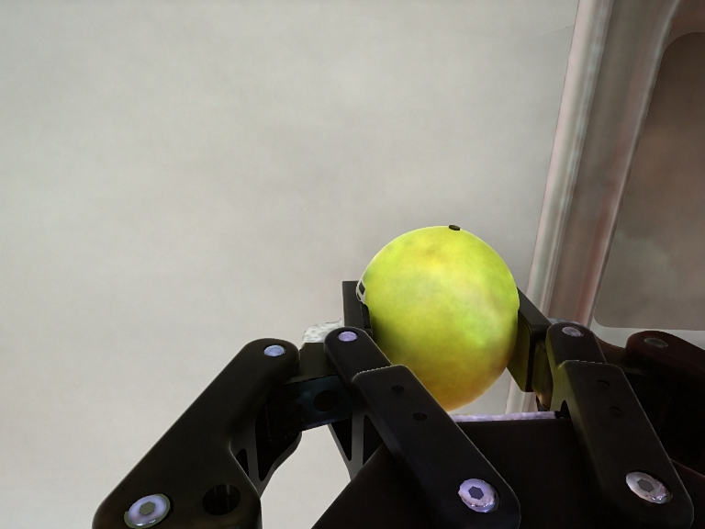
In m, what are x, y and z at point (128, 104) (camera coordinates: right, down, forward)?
(-0.097, -0.069, 0.207)

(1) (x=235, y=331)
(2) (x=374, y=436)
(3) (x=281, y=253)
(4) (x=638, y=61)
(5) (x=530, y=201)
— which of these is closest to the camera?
(2) (x=374, y=436)

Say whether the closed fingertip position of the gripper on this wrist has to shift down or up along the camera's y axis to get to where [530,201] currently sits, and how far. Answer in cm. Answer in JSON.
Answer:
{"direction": "up", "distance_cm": 4.1}

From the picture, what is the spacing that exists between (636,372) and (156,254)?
21.3cm

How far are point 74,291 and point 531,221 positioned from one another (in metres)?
0.238

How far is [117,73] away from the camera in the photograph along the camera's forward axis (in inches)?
7.93

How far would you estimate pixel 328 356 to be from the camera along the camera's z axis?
0.117m

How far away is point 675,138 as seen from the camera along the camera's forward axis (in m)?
0.295

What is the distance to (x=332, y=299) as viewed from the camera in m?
0.245

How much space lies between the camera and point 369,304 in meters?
0.141

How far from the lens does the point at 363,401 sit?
0.312ft

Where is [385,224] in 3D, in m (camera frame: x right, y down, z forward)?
(0.015, -0.018, 0.222)

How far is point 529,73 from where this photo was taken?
18.5 centimetres

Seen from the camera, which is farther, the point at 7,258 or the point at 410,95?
the point at 7,258

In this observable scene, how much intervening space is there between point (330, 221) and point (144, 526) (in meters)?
0.167

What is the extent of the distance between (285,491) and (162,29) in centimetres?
28.3

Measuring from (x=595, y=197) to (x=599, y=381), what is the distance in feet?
0.431

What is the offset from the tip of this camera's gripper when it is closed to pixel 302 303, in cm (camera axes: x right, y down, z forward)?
(-5.1, 0.6, 7.8)

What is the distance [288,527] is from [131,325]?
0.189 meters

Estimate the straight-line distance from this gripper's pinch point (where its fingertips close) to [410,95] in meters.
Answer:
0.085

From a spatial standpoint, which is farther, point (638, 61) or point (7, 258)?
point (7, 258)

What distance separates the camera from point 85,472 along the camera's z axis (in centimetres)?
33.9

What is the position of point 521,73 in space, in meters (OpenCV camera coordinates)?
(0.065, -0.074, 0.185)

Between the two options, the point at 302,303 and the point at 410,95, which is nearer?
the point at 410,95

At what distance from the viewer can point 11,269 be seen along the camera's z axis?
25.8 centimetres

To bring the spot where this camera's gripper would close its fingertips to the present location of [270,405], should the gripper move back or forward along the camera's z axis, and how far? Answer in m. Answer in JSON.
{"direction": "back", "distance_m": 0.058}

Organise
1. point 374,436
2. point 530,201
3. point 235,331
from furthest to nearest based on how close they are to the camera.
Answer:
point 235,331
point 530,201
point 374,436
